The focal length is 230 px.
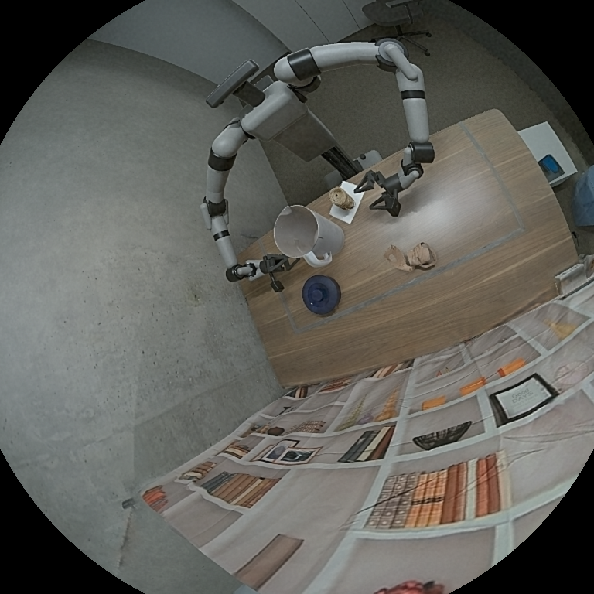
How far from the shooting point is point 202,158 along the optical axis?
1.271 meters

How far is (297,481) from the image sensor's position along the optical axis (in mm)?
357

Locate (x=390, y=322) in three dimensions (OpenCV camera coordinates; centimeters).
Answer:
(35.1, 9.4, 80.8)

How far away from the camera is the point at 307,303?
93.1 cm

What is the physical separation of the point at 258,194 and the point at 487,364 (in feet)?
5.737

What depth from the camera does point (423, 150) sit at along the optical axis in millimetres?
437

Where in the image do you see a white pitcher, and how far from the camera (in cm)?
(298, 221), 78.8 cm

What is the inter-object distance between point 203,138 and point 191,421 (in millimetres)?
1807

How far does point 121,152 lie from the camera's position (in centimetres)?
78.0

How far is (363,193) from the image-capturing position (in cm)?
79.6

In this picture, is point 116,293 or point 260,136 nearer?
point 260,136

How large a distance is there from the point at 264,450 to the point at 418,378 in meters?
0.501

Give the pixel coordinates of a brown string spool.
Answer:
[349, 203]

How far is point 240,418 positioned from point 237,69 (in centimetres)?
123.4

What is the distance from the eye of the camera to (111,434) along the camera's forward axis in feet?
1.548

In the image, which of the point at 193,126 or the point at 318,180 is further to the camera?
the point at 318,180

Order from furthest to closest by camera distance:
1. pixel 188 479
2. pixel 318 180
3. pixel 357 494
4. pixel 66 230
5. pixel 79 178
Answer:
pixel 318 180
pixel 79 178
pixel 66 230
pixel 188 479
pixel 357 494

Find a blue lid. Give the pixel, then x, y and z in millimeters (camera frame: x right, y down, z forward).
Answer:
(322, 298), at (97, 4, 880)

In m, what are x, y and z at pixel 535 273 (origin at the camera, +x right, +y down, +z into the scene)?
(0.827, -0.082, 0.485)

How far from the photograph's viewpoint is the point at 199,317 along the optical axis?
3.044 ft
